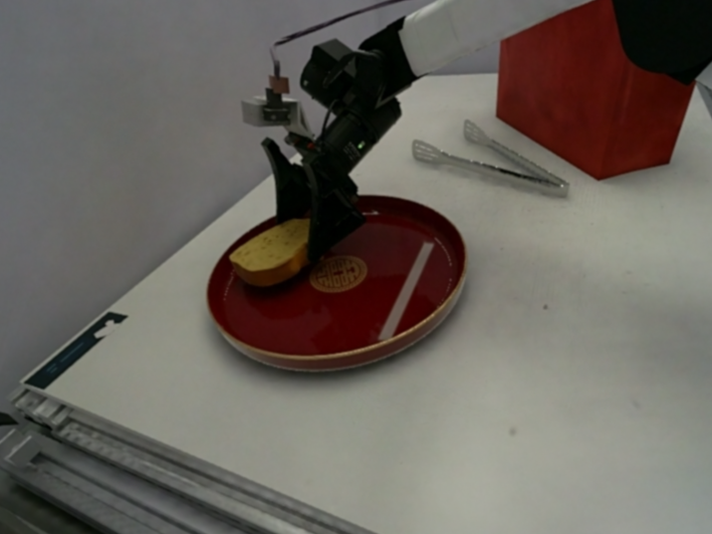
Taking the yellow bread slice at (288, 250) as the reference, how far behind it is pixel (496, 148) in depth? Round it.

22 cm.

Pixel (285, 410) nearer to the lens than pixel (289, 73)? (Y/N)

Y.

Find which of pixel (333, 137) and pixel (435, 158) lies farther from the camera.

Pixel (435, 158).

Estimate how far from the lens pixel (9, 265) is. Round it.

46 cm.

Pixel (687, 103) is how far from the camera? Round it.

56 cm.

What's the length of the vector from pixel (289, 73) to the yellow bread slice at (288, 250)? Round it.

52 cm.

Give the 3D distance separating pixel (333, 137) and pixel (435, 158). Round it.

28 cm.

